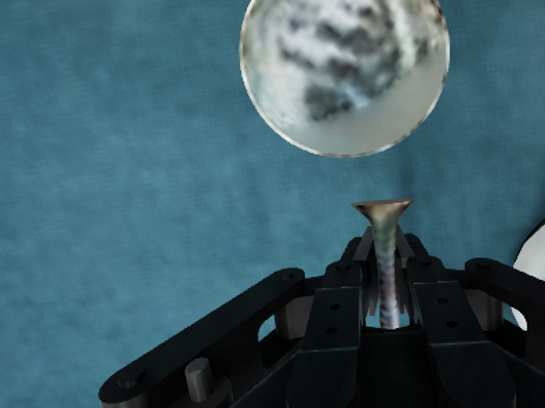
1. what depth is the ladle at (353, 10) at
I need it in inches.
5 inches
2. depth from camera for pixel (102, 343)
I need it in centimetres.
34 centimetres
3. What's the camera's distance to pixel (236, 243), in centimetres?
28 centimetres
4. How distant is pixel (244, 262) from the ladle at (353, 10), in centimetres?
20 centimetres
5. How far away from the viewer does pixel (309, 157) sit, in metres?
0.24 metres
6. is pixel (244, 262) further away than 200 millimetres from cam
yes
